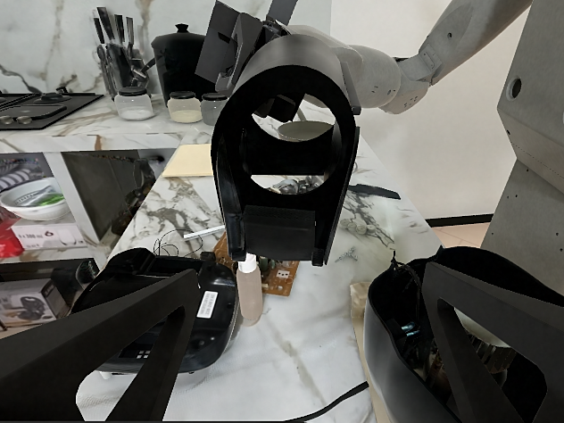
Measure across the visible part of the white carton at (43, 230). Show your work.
Real size ~ 25.3 cm
Edge pixels: (14, 234), (79, 227)
Apparent size = sqrt((79 - 14)**2 + (234 - 227)**2) = 65 px
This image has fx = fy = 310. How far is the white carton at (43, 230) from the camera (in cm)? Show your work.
Depth = focal length * real size / apparent size = 310 * 25.3 / 65 = 120.7 cm
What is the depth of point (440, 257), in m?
0.356
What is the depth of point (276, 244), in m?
0.217
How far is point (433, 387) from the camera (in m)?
0.306
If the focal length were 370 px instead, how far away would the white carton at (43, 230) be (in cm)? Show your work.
Depth = focal length * real size / apparent size = 370 * 25.3 / 65 = 144.0 cm
